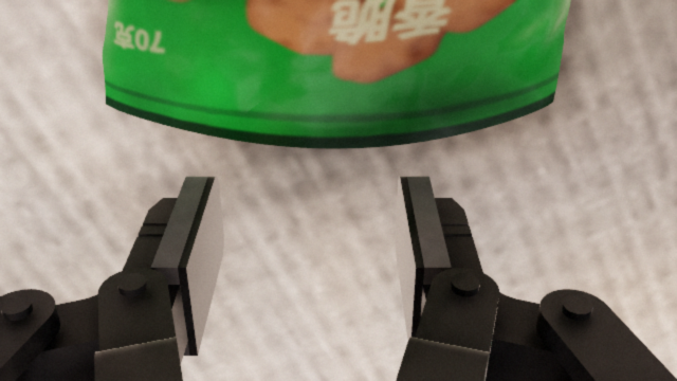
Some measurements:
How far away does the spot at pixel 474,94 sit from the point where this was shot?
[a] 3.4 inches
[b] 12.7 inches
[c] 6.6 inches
[c] 6.6 inches

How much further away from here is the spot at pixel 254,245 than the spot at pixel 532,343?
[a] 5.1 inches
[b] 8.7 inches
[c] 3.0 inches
[c] 3.0 inches

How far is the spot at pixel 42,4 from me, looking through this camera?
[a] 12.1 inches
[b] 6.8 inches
[b] 6.8 inches

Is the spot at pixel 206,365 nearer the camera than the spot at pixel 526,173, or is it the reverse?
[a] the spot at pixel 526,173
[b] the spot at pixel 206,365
[a] the spot at pixel 526,173

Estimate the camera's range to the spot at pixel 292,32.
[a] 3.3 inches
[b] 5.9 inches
[b] 5.9 inches

